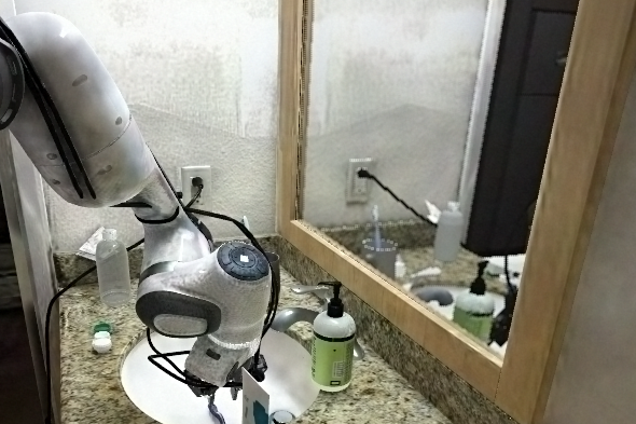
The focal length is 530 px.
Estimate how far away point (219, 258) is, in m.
0.675
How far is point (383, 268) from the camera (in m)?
0.958
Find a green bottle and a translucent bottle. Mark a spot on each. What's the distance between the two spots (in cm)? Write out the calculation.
Green bottle: pixel (341, 332), depth ≈ 82.1 cm
Translucent bottle: pixel (111, 255), depth ≈ 111.2 cm
Difference across the image ≈ 46.6 cm
Depth difference = 111.2 − 82.1 = 29.1 cm
Total distance = √(difference across the image² + depth difference²) = √(46.6² + 29.1²) = 54.9 cm
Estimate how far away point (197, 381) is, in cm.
77.0
